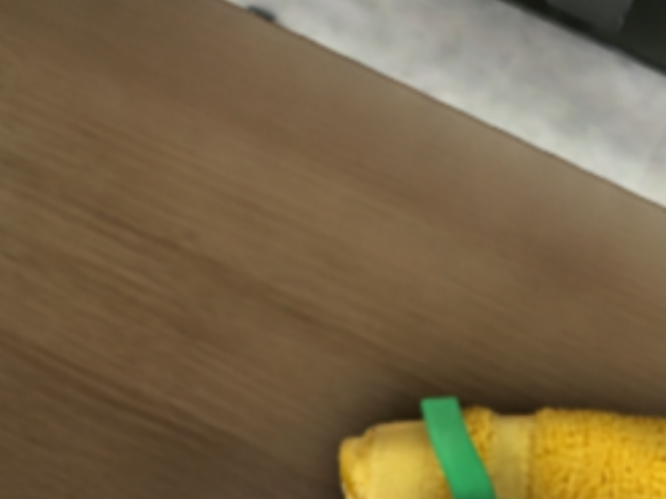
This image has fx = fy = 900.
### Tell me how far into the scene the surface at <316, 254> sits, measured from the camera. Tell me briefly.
The estimated depth of the surface at <316, 254> from the camera is 249 mm.

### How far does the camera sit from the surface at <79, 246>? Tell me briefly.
Seen from the camera, the surface at <79, 246> lies at a depth of 264 mm.

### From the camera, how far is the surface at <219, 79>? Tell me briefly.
Looking through the camera, the surface at <219, 79> is about 254 mm away.

